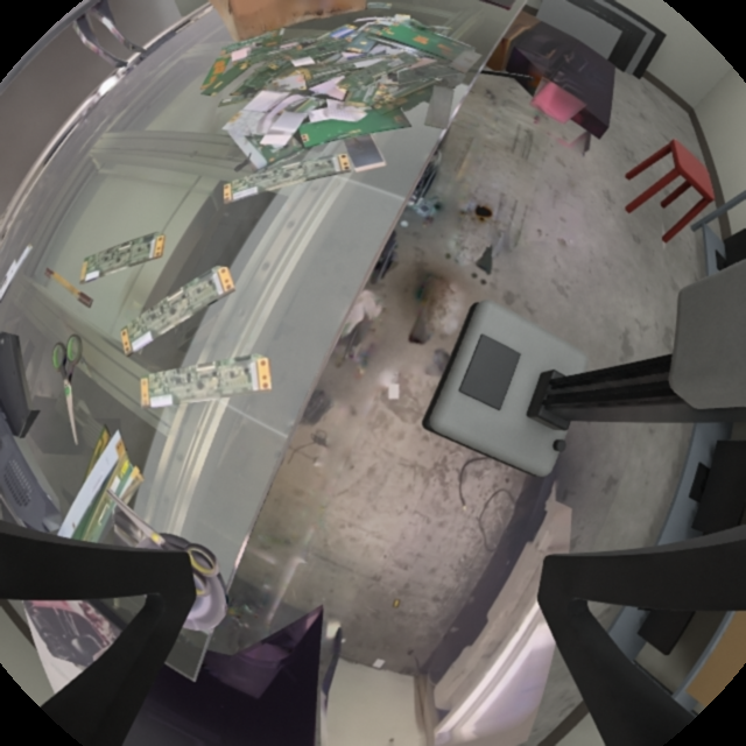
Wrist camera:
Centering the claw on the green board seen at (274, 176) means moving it 11.6 centimeters to the left and 31.6 centimeters up.
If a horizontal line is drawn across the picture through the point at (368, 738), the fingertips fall above it.
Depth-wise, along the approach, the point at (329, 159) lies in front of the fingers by 23.2 centimeters.
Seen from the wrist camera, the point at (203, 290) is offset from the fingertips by 18.1 centimeters to the left.
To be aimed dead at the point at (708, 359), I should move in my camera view up.
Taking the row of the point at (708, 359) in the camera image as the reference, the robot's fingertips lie below it.
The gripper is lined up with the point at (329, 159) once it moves 5.1 centimeters to the left and 33.8 centimeters up.
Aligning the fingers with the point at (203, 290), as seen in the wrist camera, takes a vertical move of 16.7 centimeters up.
